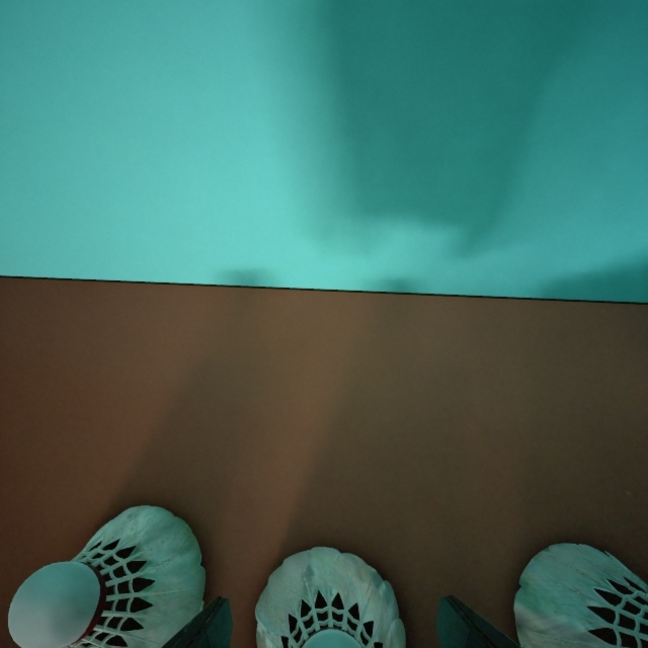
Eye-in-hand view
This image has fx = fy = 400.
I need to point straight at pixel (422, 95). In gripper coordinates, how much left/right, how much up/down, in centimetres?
3.6 centimetres to the right; 11.6 centimetres up.
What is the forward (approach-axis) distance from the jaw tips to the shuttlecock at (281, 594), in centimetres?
4.0 centimetres.
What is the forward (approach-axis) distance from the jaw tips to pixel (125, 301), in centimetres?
17.8 centimetres.
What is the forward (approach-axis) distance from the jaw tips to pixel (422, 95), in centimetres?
11.3 centimetres.
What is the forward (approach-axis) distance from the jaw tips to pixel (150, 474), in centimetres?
9.0 centimetres.
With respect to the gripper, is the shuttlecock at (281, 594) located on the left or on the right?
Left.
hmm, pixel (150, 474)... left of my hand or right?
Left.
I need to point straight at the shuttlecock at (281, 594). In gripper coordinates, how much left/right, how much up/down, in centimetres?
1.9 centimetres to the left; 6.5 centimetres down.
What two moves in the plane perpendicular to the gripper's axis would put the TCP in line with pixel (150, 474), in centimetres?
8.9 centimetres to the left; 5.1 centimetres down.
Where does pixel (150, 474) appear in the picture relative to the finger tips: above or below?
Above.
